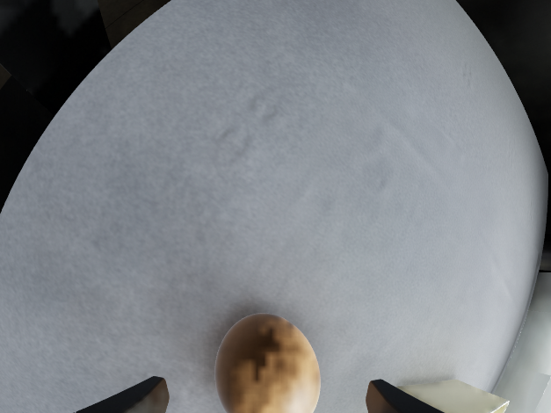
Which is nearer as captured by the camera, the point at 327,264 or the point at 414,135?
the point at 327,264

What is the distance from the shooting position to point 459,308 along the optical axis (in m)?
0.173

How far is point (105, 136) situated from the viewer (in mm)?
94

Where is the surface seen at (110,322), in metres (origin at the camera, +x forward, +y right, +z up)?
(0.089, -0.073, -0.051)

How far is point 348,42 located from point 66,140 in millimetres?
172

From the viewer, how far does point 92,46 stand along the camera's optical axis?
10.22 inches

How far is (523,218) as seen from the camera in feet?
0.817

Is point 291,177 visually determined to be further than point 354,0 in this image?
No

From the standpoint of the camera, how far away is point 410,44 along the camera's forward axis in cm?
17.0

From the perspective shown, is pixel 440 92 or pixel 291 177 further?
pixel 440 92

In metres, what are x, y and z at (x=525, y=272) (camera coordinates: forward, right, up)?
(0.257, 0.391, -0.097)

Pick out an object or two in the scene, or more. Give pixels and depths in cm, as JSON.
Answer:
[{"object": "brown egg", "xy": [275, 391], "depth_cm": 7.0}]

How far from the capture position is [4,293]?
0.226 ft

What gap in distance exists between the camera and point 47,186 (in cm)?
8.3

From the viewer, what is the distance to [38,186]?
3.18 inches

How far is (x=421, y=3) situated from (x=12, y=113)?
2.998 ft

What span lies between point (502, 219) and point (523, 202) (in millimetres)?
112

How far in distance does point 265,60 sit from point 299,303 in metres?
0.127
